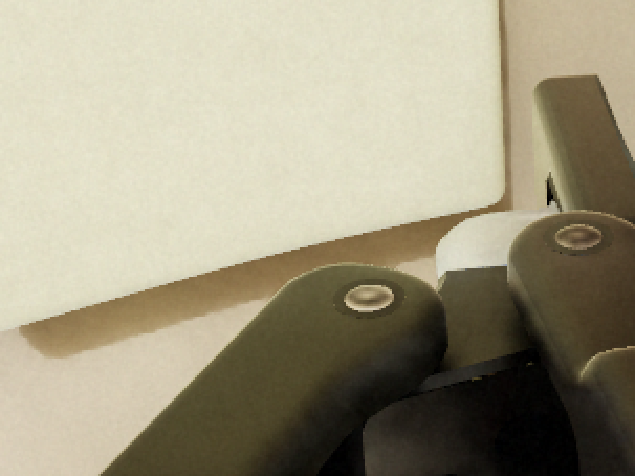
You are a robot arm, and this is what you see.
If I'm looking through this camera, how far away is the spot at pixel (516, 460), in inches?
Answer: around 4.9 in
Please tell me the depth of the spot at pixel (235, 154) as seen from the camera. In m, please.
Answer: around 0.169 m
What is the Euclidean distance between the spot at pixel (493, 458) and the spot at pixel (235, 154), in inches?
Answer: around 2.3 in
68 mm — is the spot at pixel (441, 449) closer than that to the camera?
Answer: no
